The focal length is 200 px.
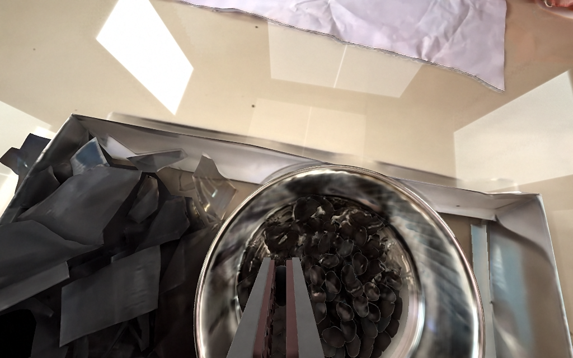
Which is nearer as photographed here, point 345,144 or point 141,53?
point 345,144

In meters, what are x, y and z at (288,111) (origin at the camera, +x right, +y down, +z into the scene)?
(0.002, -0.086, 0.255)

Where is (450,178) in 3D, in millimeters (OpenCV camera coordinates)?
(186, 0, 229)

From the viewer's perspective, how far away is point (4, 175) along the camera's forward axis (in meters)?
0.232

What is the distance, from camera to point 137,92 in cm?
26.4

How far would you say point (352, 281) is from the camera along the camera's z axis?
0.561 feet

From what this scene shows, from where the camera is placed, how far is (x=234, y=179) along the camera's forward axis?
22.7 cm

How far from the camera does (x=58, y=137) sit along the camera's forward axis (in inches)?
7.58

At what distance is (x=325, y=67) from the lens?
0.275 metres

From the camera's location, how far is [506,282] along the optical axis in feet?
0.606

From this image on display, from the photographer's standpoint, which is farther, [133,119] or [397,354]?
[133,119]

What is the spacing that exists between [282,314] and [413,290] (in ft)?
0.412

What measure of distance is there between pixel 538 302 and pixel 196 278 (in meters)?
0.288

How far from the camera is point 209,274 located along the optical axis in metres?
0.157

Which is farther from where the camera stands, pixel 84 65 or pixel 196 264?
pixel 84 65

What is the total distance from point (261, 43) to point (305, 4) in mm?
95

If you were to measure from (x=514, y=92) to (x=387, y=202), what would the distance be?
0.827 ft
